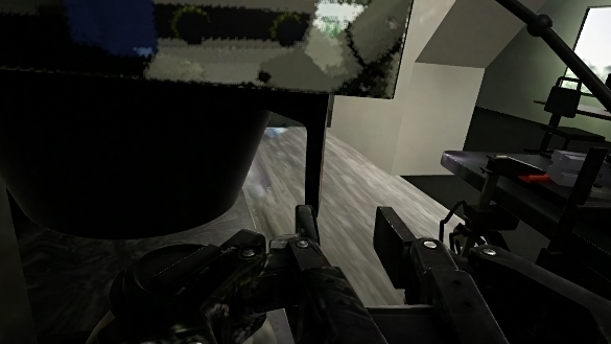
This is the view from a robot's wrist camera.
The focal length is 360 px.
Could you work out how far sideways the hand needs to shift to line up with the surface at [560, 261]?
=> From here, 29.9 centimeters right.
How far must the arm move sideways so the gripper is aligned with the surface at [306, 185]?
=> Probably 1.5 centimeters left.
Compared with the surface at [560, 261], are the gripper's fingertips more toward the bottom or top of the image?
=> The gripper's fingertips are closer to the top edge than the surface at [560, 261].
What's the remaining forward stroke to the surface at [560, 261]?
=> Around 20.0 centimeters forward.
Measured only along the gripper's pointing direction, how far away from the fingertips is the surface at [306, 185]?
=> It's 3.1 centimeters.
